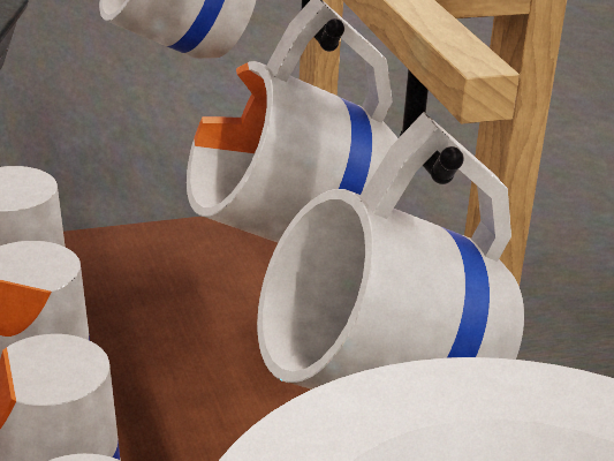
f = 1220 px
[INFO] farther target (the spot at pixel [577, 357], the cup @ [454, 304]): The spot at pixel [577, 357].
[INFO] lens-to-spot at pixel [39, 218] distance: 22 inches.
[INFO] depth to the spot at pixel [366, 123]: 16 inches.
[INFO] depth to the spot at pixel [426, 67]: 12 inches.
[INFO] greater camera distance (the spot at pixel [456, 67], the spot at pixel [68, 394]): The spot at pixel [68, 394].
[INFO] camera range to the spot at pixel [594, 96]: 35 inches.
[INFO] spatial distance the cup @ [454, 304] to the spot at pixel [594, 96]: 24 inches.
